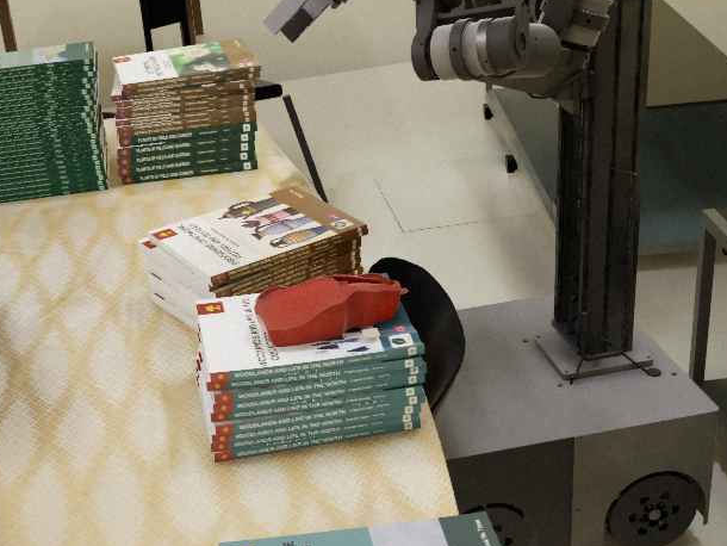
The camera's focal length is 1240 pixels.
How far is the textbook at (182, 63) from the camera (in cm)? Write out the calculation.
True size ≈ 27.3 cm
Edge pixels: (117, 73), (252, 54)
Size in pixels = √((252 - 117)² + (73 - 54)²) = 136 px
Depth = focal length × true size / size in pixels = 1240 × 27.3 / 136 = 248.9 cm
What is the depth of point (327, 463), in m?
1.573
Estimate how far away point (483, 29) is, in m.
1.541
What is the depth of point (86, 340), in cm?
192.6
